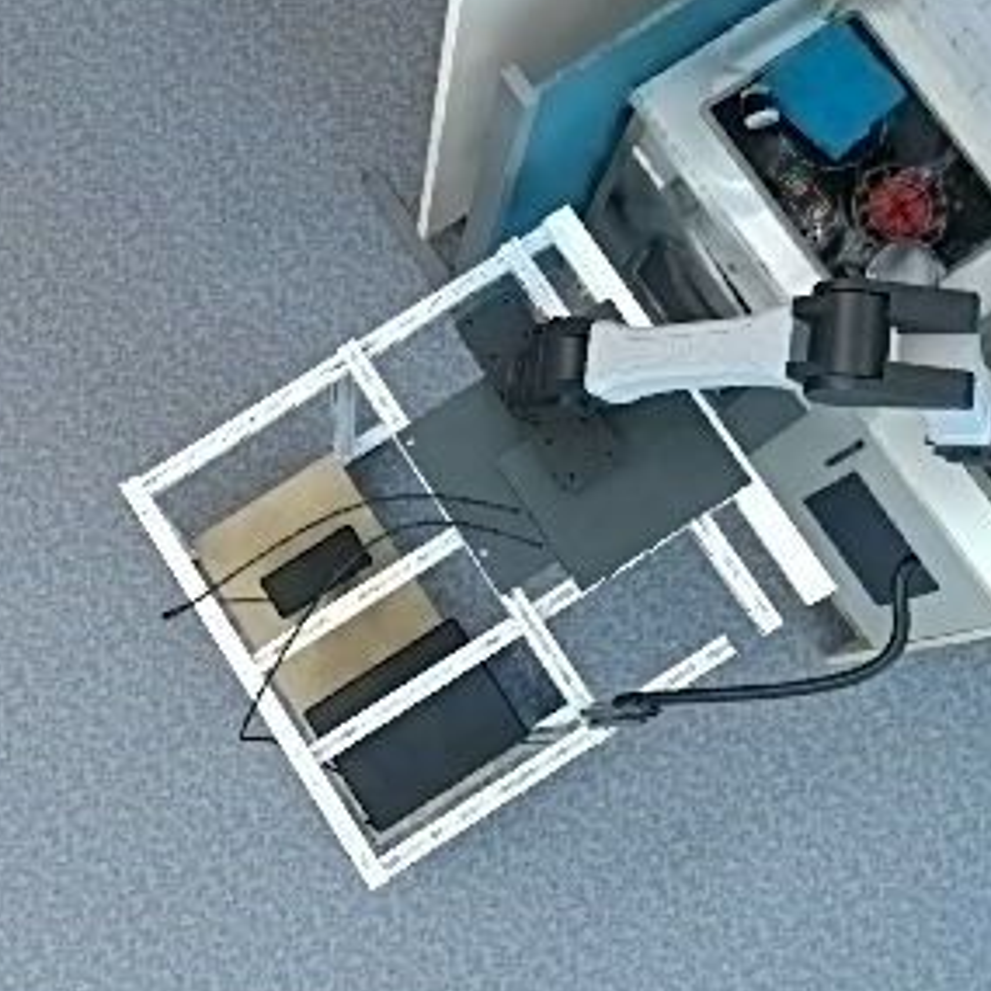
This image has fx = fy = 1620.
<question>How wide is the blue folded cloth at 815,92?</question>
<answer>about 0.4 feet</answer>
